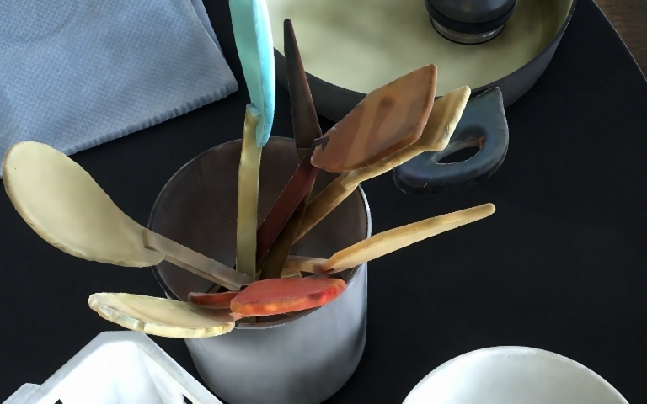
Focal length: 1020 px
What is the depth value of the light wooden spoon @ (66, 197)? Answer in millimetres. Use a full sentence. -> The range from the camera to the light wooden spoon @ (66, 197) is 547 millimetres.
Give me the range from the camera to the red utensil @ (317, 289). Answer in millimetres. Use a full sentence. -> Measured from the camera, the red utensil @ (317, 289) is 515 millimetres away.
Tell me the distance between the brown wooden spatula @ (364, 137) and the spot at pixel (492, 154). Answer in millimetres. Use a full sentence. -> As the crow flies, the brown wooden spatula @ (364, 137) to the spot at pixel (492, 154) is 189 millimetres.
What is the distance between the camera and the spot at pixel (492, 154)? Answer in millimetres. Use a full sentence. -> In this image, the depth of the spot at pixel (492, 154) is roughly 717 millimetres.
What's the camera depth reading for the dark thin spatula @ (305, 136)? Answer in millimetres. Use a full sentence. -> Measured from the camera, the dark thin spatula @ (305, 136) is 620 millimetres away.
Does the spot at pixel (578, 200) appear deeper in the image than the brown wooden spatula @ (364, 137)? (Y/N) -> Y
